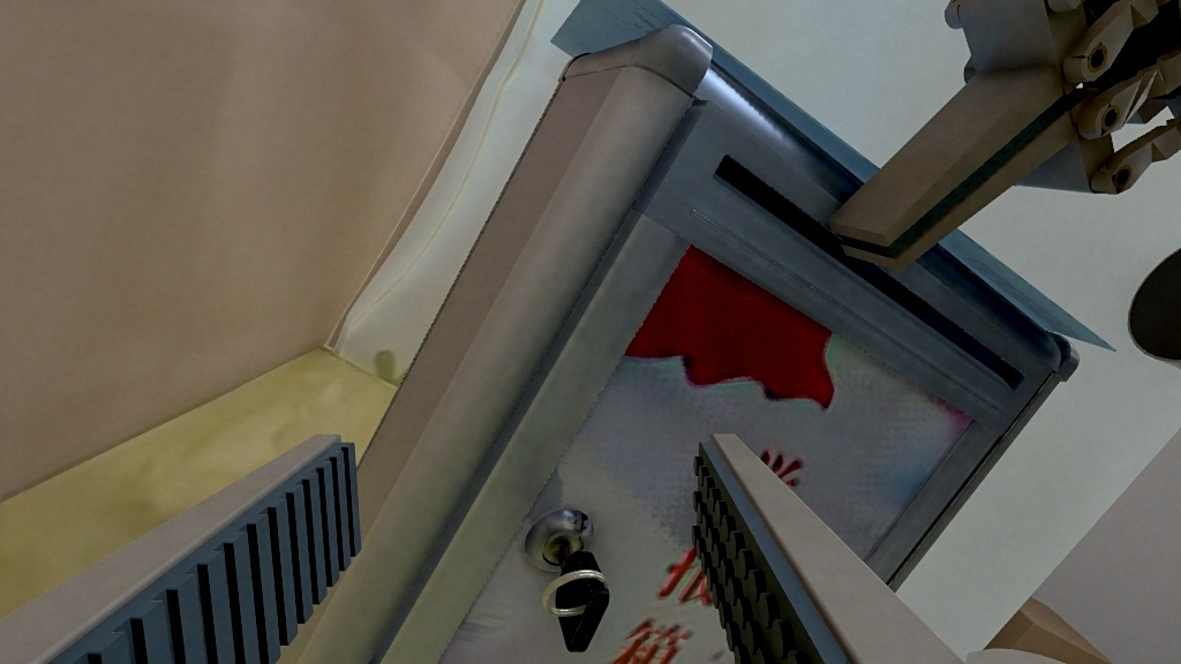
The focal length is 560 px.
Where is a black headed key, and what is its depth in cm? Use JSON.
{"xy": [581, 600], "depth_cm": 14.9}
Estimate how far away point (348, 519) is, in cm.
9.2
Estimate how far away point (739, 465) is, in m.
0.08
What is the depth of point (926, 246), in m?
0.14
